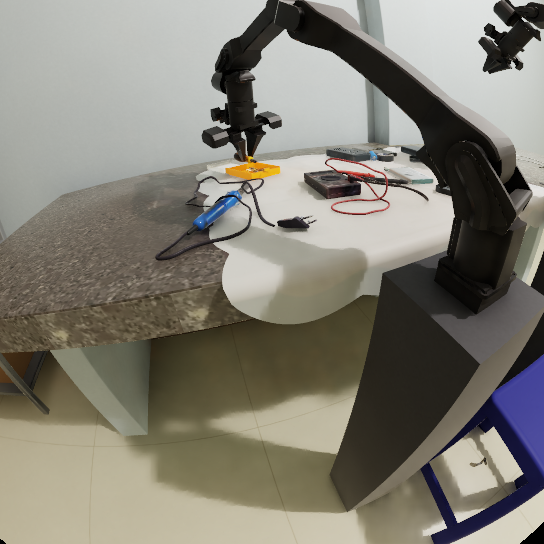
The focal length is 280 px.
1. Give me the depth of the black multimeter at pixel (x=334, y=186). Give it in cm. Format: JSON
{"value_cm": 45.6}
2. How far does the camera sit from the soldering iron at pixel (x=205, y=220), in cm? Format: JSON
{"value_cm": 39.1}
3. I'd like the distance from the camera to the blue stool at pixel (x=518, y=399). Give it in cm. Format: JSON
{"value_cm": 35.6}
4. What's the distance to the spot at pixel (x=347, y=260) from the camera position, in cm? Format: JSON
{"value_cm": 30.7}
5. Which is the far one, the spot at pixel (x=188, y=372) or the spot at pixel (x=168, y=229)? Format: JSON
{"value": "spot at pixel (x=188, y=372)"}
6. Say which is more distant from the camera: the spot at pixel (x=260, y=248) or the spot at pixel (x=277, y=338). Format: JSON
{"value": "spot at pixel (x=277, y=338)"}
